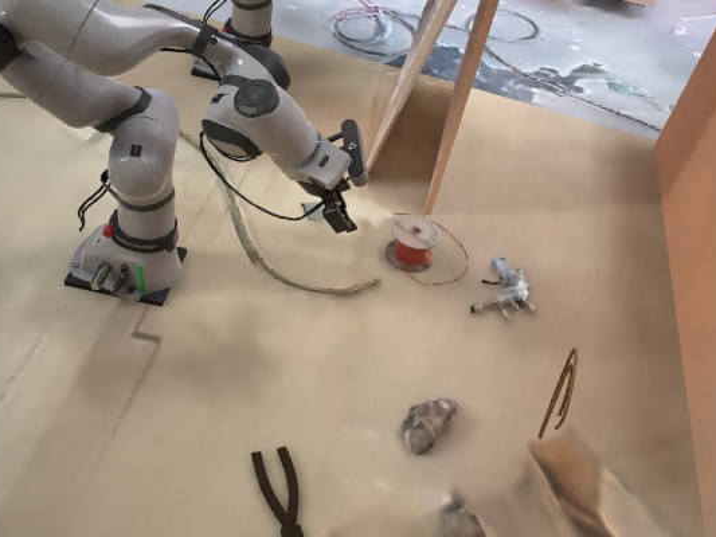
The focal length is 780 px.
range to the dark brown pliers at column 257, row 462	1.38 metres
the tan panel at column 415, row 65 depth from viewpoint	1.78 metres
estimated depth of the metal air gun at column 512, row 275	1.83 metres
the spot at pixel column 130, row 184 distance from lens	1.35 metres
